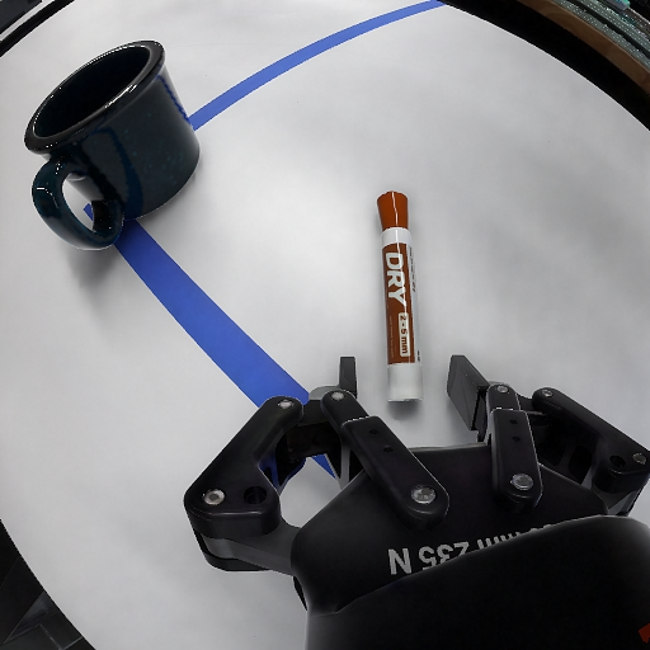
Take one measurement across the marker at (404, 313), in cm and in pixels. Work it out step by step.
True span ≈ 1.7 cm
Edge pixels: (384, 314), (418, 313)
Apparent span = √((418 − 384)² + (314 − 313)²) = 34 px
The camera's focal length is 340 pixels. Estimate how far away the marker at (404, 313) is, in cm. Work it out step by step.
Depth = focal length × true span / apparent span = 340 × 1.7 / 34 = 17.0 cm
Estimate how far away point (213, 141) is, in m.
0.226
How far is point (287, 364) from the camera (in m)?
0.177
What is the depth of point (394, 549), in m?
0.059
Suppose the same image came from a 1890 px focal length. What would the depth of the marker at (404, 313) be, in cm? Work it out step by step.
Depth = focal length × true span / apparent span = 1890 × 1.7 / 34 = 94.5 cm
